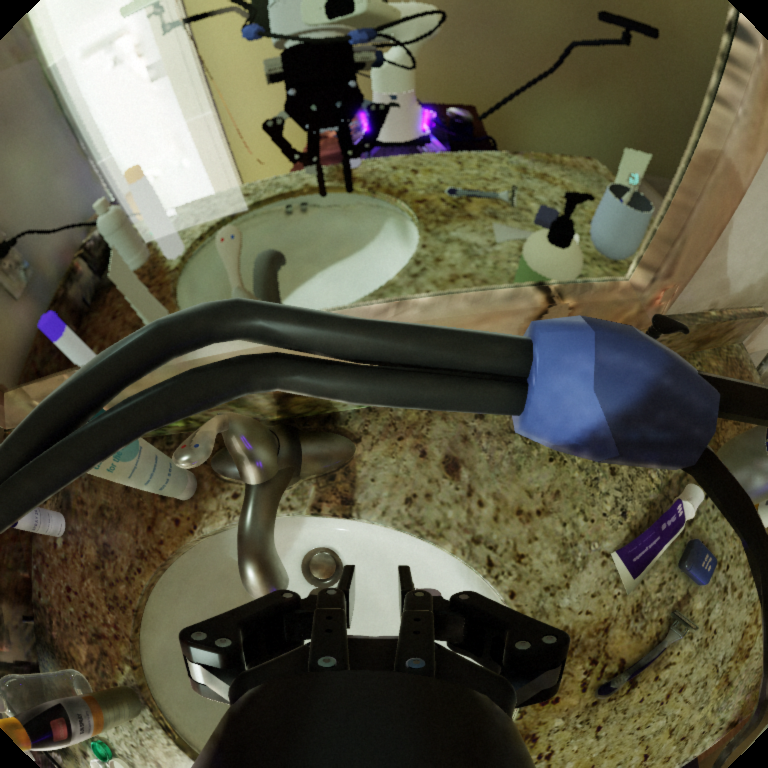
gripper to the shaving razor move?? left right up down fwd back
Options: 8.6 inches to the left; 7.1 inches up; 1.9 inches forward | 8.6 inches to the left; 7.1 inches down; 1.9 inches forward | 8.6 inches to the right; 7.1 inches down; 1.9 inches forward | 8.6 inches to the right; 7.1 inches up; 1.9 inches forward

8.6 inches to the right; 7.1 inches down; 1.9 inches forward

Compute the distance along the gripper's forward axis from the finger tips to pixel column 88, row 550.
Options: 5.6 inches | 3.4 inches

5.6 inches

whats the distance to the blue dental floss box at column 702, row 571 from the gripper fingers
Options: 7.3 inches | 14.4 inches

14.4 inches

What lateral correction lines the TCP up with the slim bottle at column 130, row 694?
Options: 11.0 inches to the left | 11.0 inches to the right

11.0 inches to the left

Compare the purple toothpaste tube at column 631, row 557 and the silver faucet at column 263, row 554: which is nearer the fingertips?
Options: the purple toothpaste tube | the silver faucet

the silver faucet

